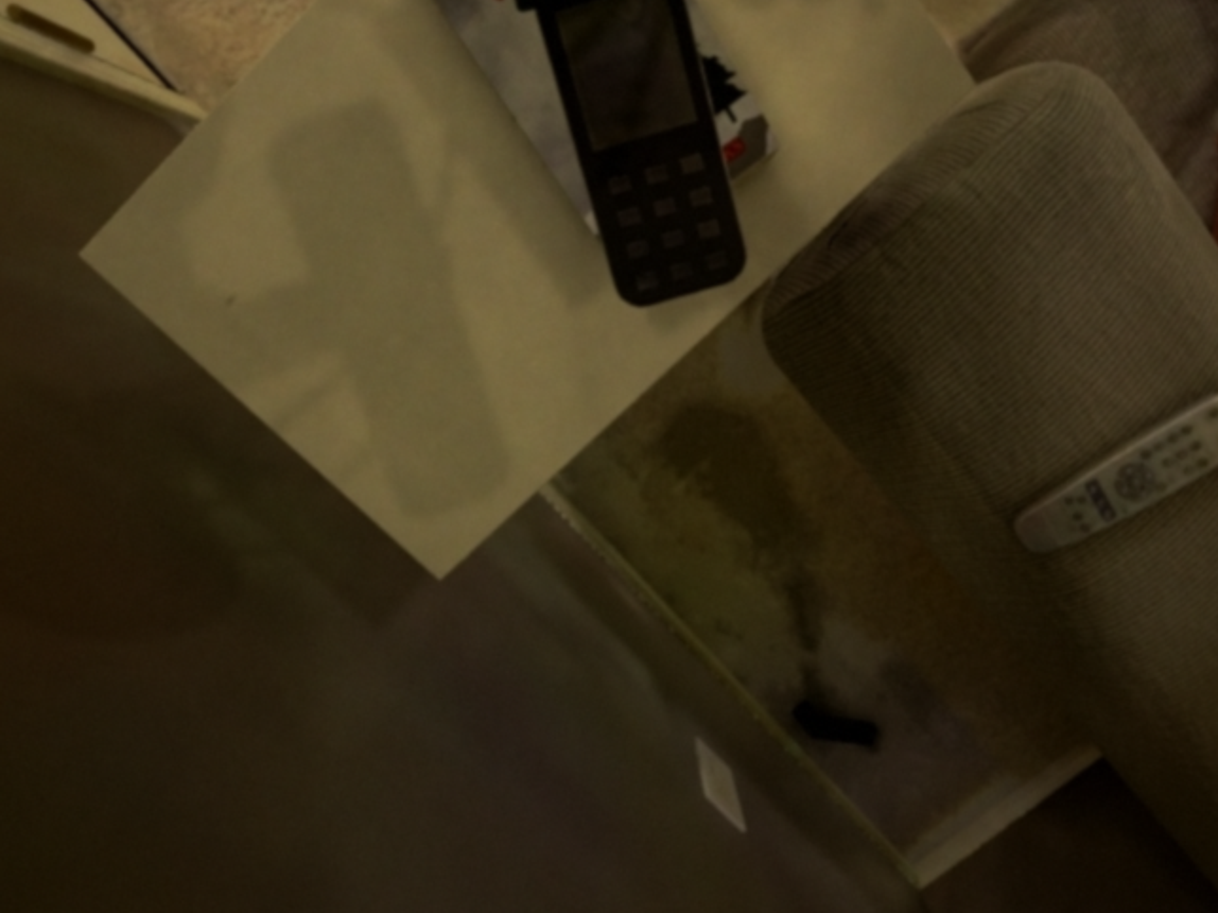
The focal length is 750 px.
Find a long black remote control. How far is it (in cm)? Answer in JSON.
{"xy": [625, 76], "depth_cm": 27.3}
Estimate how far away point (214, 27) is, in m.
1.016
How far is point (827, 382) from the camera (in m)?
0.605
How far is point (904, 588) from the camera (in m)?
1.308
